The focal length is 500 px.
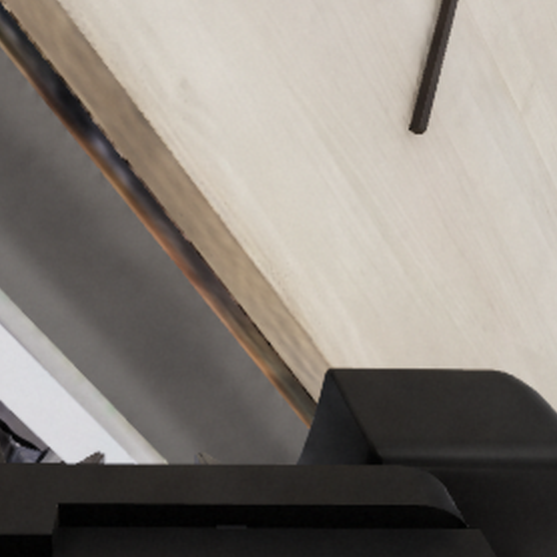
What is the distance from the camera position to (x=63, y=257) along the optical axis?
300 mm

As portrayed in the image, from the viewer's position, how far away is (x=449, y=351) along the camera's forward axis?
31.0 cm

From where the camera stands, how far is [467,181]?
1.044 ft

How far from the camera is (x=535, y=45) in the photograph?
0.381m

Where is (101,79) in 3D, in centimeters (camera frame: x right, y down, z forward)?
(-6.3, -6.9, 15.6)

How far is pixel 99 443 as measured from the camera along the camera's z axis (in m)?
0.223

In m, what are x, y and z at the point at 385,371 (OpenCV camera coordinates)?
(0.009, 0.008, 0.055)

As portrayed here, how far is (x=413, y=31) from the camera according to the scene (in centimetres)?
27.3

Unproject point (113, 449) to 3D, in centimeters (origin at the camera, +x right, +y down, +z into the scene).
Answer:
(-7.4, 6.9, 22.8)

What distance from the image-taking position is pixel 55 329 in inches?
11.97

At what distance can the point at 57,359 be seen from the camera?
0.227 m

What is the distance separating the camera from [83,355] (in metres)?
0.320
